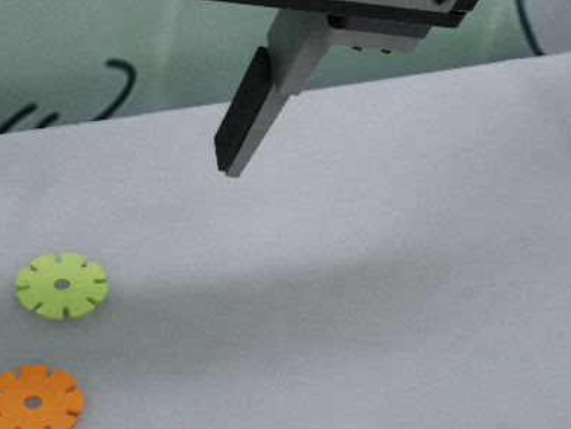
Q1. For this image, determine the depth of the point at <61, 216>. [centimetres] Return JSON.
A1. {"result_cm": 56.1}

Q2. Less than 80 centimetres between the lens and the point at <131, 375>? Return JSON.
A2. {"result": true}

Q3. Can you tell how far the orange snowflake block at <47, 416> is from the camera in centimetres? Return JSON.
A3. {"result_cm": 48.4}

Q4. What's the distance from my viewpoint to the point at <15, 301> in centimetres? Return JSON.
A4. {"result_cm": 52.5}

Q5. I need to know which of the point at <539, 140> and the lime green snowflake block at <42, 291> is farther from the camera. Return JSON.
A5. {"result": "point at <539, 140>"}

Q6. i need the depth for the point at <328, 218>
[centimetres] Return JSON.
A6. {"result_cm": 57.3}

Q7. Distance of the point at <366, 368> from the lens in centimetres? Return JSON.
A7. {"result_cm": 51.6}

